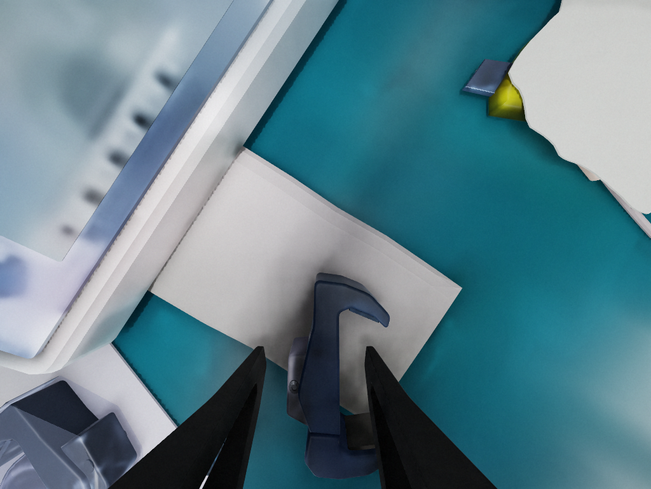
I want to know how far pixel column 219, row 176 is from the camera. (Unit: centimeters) 11.5
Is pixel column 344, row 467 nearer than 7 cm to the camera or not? No
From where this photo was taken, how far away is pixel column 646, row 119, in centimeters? 11.1
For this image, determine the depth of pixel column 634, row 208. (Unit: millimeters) 124
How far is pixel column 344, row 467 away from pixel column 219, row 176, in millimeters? 148
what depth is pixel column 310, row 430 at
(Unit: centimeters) 9.9
